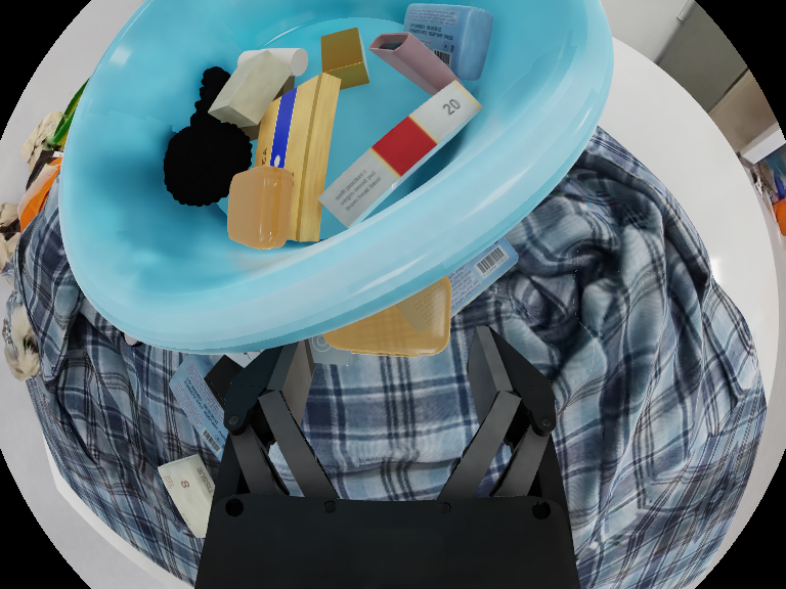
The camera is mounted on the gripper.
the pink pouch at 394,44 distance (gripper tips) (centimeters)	16.1
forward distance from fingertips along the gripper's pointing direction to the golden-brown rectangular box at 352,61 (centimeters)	10.8
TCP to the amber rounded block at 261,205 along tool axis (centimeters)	1.8
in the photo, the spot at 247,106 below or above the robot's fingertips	above
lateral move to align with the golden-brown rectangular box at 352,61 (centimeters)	2.6 left
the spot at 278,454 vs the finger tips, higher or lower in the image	lower
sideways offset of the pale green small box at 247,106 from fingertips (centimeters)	8.9 left
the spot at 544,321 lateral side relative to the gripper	right
